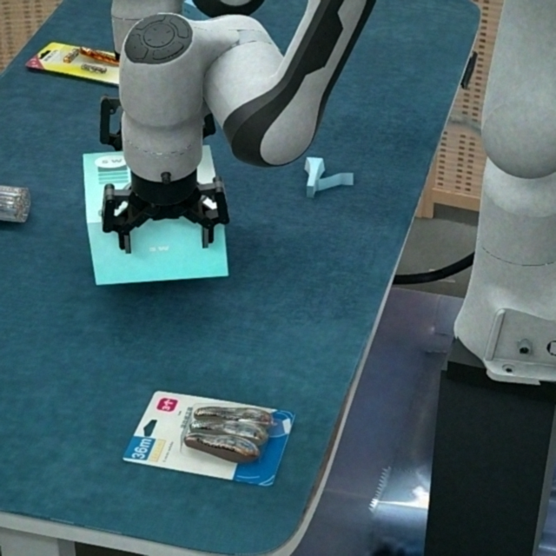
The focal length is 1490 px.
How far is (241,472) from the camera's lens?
163.4 centimetres

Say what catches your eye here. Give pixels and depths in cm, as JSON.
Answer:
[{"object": "razor blister pack", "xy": [84, 62], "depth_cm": 239.7}]

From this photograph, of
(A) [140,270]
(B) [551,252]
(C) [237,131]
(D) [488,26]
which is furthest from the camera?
(D) [488,26]

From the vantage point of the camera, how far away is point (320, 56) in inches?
58.39

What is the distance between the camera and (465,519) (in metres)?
1.911

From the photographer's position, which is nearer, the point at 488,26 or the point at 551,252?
the point at 551,252

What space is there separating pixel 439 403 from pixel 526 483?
0.153 meters

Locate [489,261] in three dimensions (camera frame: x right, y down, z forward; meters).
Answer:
(0.242, -0.018, 1.706)

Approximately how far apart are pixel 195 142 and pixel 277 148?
12.1 centimetres

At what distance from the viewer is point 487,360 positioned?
5.739 ft

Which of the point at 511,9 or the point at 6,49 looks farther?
the point at 6,49

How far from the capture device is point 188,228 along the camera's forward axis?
1783mm

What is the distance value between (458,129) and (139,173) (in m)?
1.675

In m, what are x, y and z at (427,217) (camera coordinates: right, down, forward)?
(0.337, -0.136, 3.349)

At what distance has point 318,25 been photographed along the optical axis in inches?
57.59

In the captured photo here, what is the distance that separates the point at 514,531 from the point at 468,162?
1460 millimetres

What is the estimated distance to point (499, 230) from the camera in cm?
167.3

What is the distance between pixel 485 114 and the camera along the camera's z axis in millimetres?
1542
